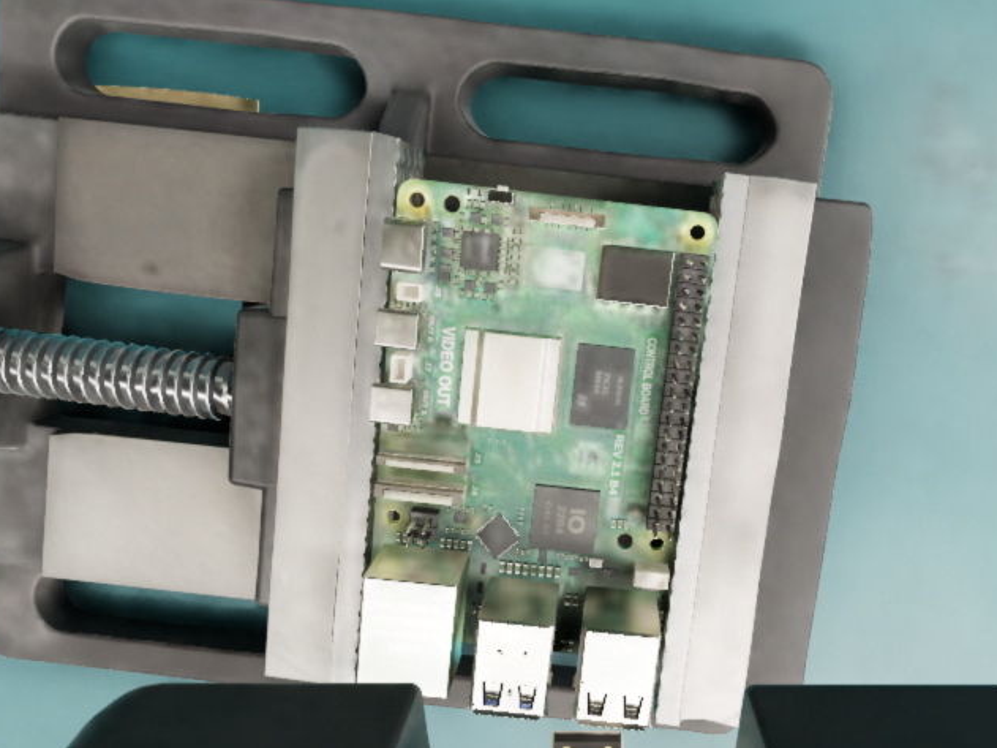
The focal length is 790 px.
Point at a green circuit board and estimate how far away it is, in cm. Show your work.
Position in the image: (558, 445)
Edges: (486, 714), (555, 194)
Span in pixels = sqrt((555 - 486)^2 + (714 - 194)^2) = 525 px
Physical span ≈ 8.9 cm
Depth = focal length * physical span / span in pixels = 790 * 8.9 / 525 = 13.4 cm
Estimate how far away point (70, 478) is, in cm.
17.0
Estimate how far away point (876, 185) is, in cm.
19.3
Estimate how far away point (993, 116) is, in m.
0.19
